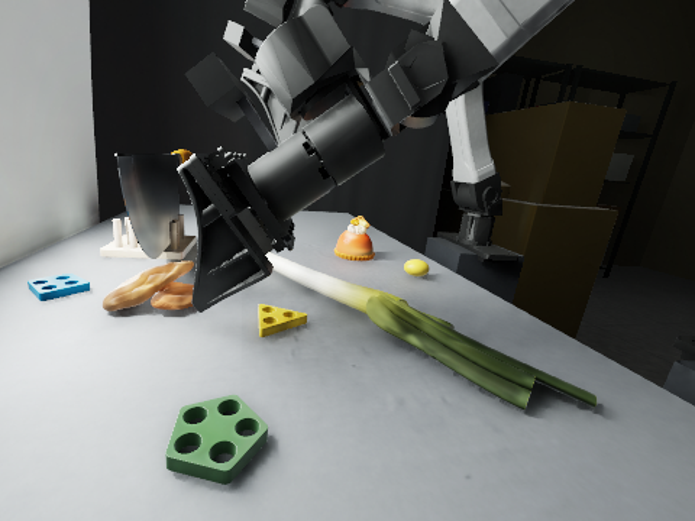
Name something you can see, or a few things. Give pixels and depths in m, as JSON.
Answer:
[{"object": "kitchen knife", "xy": [142, 175], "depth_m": 0.323}, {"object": "long vegetable", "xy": [497, 378], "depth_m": 0.244}, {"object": "yellow triangle block", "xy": [270, 316], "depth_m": 0.295}, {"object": "green pentagon block", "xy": [223, 433], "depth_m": 0.165}, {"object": "orange toy cake", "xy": [354, 238], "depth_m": 0.527}, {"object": "blue block", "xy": [49, 284], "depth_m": 0.299}]

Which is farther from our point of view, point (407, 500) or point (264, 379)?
point (264, 379)

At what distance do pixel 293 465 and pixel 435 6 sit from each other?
2.105 ft

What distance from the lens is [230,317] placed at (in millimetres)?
301

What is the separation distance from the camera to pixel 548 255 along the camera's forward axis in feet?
4.42

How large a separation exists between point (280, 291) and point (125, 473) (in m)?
0.24

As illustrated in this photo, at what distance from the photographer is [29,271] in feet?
1.13

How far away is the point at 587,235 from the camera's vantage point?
137.1 centimetres

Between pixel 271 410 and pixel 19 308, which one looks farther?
pixel 19 308

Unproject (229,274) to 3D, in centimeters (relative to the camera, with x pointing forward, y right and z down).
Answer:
(26.2, -9.8, 1.1)

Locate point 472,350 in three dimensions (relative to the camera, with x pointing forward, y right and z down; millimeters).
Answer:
(260, 92, 68)

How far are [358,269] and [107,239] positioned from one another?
1.324 ft

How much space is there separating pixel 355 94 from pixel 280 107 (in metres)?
0.27

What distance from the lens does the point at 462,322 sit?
356 millimetres

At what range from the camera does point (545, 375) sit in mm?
250

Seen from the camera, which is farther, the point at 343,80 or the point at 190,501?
the point at 343,80

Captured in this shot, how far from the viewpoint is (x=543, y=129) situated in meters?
1.34

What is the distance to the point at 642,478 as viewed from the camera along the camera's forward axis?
0.19m
